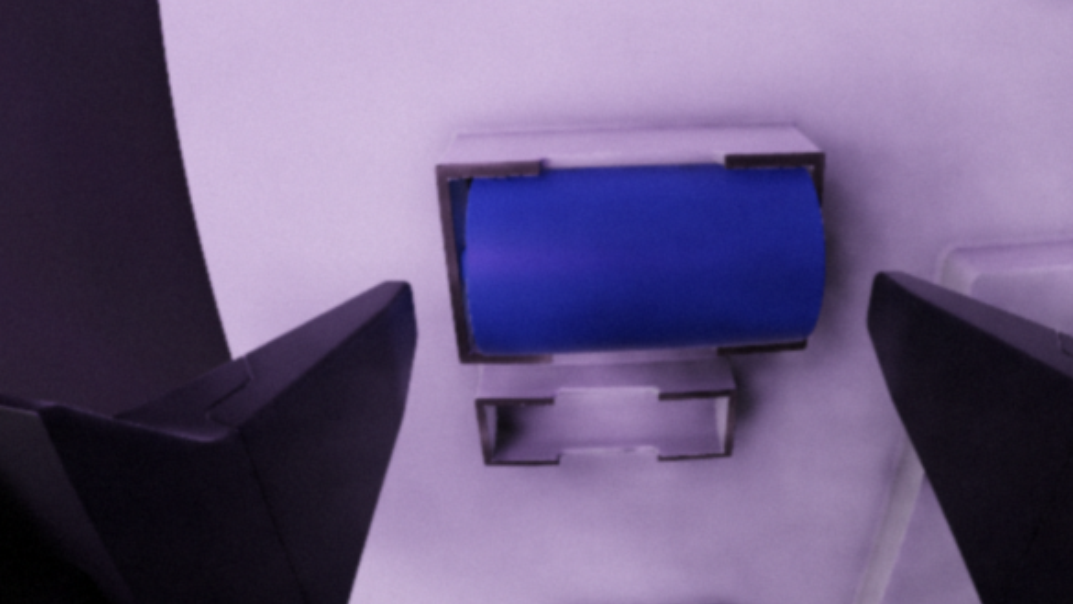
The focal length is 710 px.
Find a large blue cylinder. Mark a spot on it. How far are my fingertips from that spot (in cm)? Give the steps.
Where the fingertips would meet: pixel (648, 311), depth ≈ 11.0 cm
Large blue cylinder: pixel (760, 245), depth ≈ 10.9 cm
Ahead = object depth - fingertip depth = 10.9 - 11.0 = -0.1 cm
Right of the fingertips ≈ 1.8 cm
Down from the fingertips ≈ -1.0 cm
Total distance = sqrt(ahead^2 + right^2 + down^2) = sqrt((-0.1)^2 + 1.8^2 + (-1.0)^2) = 2.1 cm
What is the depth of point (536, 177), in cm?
11.7
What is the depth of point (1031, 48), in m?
0.129
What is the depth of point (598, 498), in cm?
16.7
